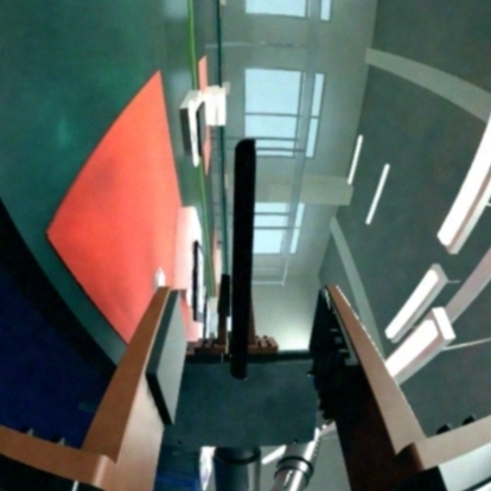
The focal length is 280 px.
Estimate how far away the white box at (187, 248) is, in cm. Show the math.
Physical span ~ 20.1 cm
Opposite edges: (184, 301), (190, 206)
Span in pixels = sqrt((190 - 184)**2 + (301 - 206)**2) = 95 px
Distance = focal length * physical span / span in pixels = 280 * 20.1 / 95 = 59.2 cm
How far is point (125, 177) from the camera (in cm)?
27.3
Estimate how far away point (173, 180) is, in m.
0.517
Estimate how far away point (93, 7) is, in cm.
14.0
